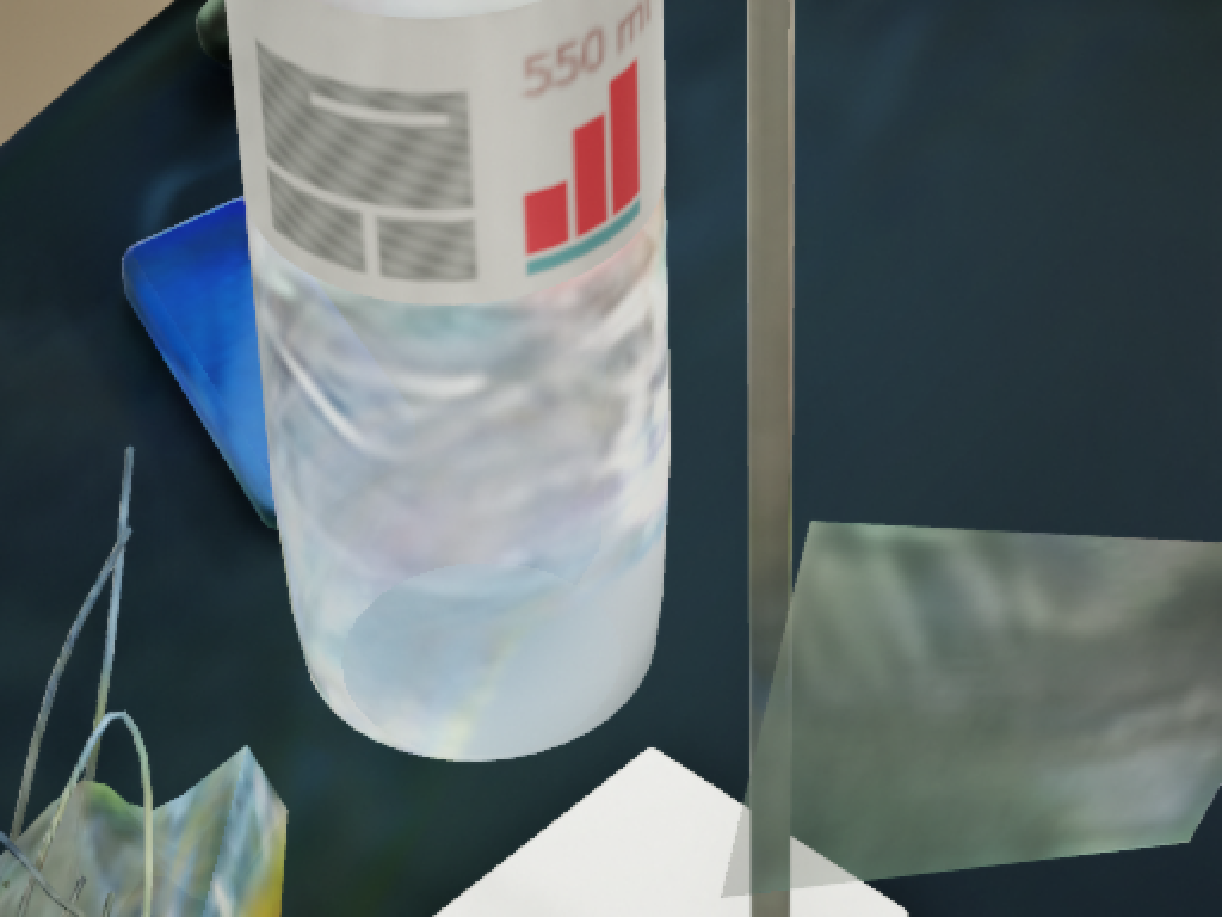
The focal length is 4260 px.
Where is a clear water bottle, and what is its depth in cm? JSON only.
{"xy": [404, 311], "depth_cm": 64.4}
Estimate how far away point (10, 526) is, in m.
0.765
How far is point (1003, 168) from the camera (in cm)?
83.8
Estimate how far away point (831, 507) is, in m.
0.764
